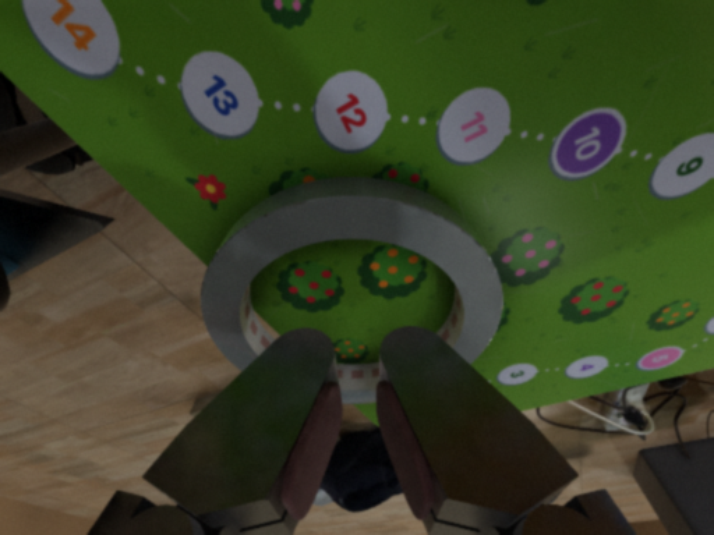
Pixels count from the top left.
Q1. What's the camera's distance to the surface at (41, 343)?
A1. 60.1 cm

Q2. The surface at (420, 121) and the surface at (6, 502): which of them is farther from the lens?
A2. the surface at (6, 502)

Q3. I want to know how far the surface at (406, 6) is from the camera.
A3. 7.2 cm

Q4. please estimate depth for the surface at (511, 10)
A4. 7.2 cm

